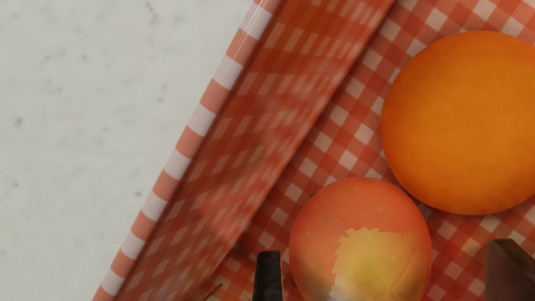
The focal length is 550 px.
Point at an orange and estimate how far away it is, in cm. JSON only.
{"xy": [463, 92], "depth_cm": 15.1}
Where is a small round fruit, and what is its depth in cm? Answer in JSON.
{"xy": [356, 222], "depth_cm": 15.5}
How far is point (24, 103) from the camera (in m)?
0.22
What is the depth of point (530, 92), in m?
0.15
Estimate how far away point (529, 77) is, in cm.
15.1
